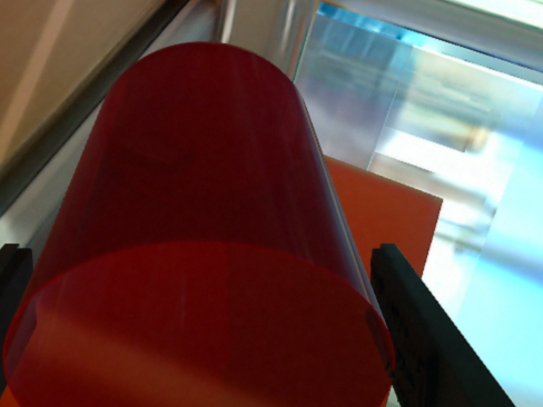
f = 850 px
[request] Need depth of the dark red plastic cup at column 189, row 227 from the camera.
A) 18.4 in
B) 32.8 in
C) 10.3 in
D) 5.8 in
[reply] D
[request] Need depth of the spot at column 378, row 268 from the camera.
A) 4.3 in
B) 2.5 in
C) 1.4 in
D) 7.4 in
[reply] D
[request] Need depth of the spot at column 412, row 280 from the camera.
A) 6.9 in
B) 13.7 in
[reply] A
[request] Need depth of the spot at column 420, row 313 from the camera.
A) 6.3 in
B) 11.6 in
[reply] A
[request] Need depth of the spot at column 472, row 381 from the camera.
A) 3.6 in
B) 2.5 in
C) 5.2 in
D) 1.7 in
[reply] C
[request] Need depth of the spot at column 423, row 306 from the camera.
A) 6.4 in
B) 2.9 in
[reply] A
